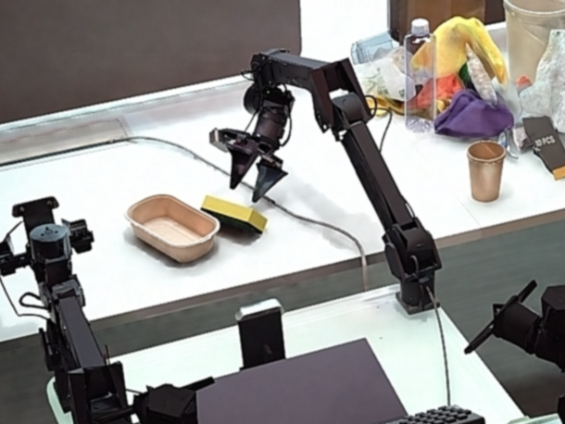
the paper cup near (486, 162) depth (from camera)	3.43 metres.
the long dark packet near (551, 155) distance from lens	3.58 metres.
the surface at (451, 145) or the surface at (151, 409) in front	The surface at (151, 409).
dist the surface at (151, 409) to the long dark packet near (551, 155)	1.45 metres.
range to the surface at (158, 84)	3.84 metres.
